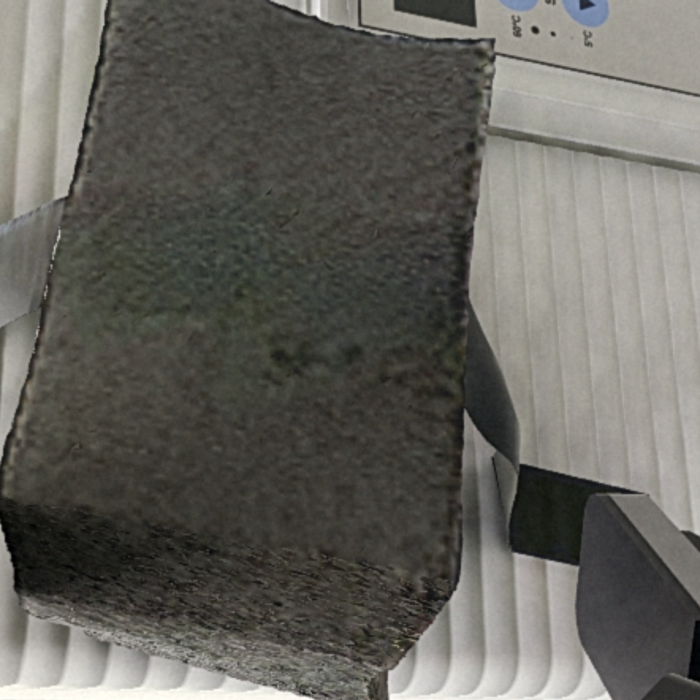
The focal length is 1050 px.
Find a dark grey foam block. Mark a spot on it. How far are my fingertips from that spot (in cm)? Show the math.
Where the fingertips would meet: pixel (270, 535), depth: about 15.1 cm
Dark grey foam block: pixel (216, 301), depth: about 14.6 cm
Forward = object depth - fingertip depth = 14.6 - 15.1 = -0.5 cm
Right of the fingertips: about -0.8 cm
Down from the fingertips: about -3.3 cm
Straight-line distance = sqrt(forward^2 + right^2 + down^2) = sqrt((-0.5)^2 + (-0.8)^2 + (-3.3)^2) = 3.4 cm
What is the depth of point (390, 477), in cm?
13.9
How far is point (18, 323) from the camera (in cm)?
20.5
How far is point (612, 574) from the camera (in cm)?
13.1
